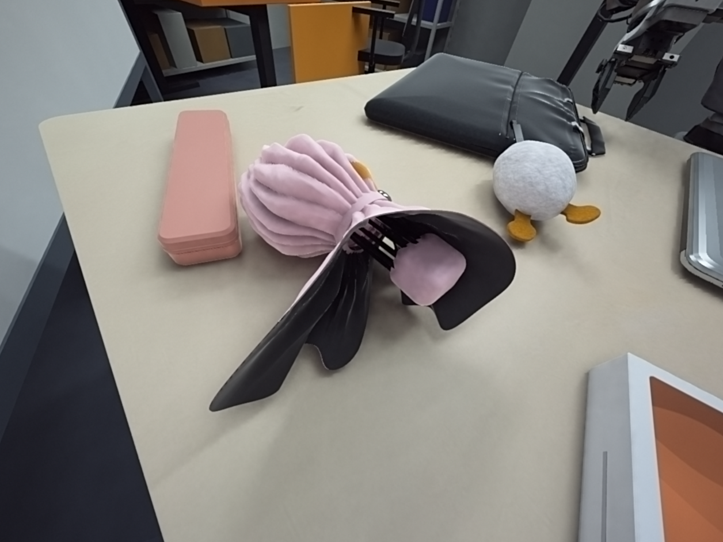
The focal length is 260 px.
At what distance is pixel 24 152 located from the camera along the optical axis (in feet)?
1.406

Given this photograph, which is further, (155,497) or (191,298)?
(191,298)

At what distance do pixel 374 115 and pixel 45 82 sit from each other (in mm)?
693

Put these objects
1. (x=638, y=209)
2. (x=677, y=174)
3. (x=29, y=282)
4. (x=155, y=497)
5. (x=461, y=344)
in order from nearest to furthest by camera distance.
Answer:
(x=155, y=497), (x=461, y=344), (x=638, y=209), (x=677, y=174), (x=29, y=282)

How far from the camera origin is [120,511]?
2.061 feet

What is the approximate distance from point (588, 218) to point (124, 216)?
0.374 m

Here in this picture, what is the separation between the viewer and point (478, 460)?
129 millimetres

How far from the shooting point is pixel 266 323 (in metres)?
0.162

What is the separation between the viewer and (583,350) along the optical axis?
173 millimetres

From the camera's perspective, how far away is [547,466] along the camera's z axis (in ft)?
0.427

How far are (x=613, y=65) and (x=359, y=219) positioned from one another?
537 millimetres

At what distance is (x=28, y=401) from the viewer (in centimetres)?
74.2

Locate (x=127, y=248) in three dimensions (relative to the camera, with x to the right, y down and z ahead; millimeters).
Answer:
(-170, -16, 186)

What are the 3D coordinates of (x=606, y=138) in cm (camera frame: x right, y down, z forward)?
(39.9, -21.7, 42.1)

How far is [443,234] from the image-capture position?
0.499 ft

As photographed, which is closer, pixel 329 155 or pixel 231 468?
pixel 231 468

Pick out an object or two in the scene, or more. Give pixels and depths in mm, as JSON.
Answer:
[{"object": "black laptop bag", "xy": [448, 106], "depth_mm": 354}]

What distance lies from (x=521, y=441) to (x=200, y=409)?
0.166 metres
